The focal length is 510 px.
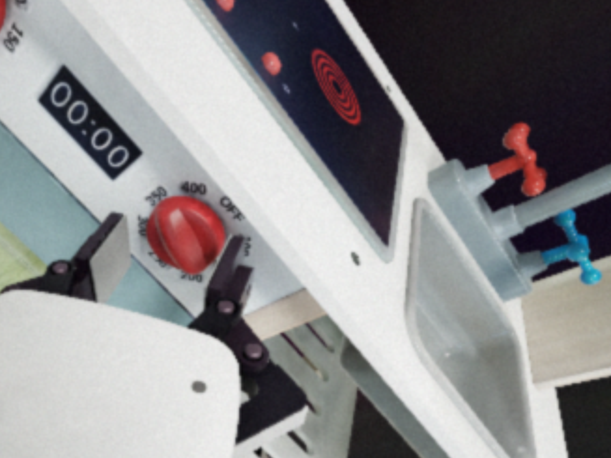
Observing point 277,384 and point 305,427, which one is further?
point 305,427

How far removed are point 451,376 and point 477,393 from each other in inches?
1.06

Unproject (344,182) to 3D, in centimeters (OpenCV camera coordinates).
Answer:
(1.7, -2.1, 29.3)

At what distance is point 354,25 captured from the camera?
0.454 metres

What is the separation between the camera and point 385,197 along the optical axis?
13.24 inches

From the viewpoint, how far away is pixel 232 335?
0.190 meters

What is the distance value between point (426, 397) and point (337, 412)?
280 millimetres

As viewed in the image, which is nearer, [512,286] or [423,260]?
[423,260]

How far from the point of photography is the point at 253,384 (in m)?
0.177

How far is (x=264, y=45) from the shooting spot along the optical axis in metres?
0.283

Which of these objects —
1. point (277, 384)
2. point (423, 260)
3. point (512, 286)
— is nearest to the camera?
point (277, 384)

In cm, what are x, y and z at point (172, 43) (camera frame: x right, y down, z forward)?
(-5.5, -7.2, 21.7)

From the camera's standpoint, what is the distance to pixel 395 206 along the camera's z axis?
34.4cm

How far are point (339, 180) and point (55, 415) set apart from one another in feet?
0.645

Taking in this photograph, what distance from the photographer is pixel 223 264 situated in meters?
0.211

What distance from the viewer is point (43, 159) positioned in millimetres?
240

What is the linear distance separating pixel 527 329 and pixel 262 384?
0.376m
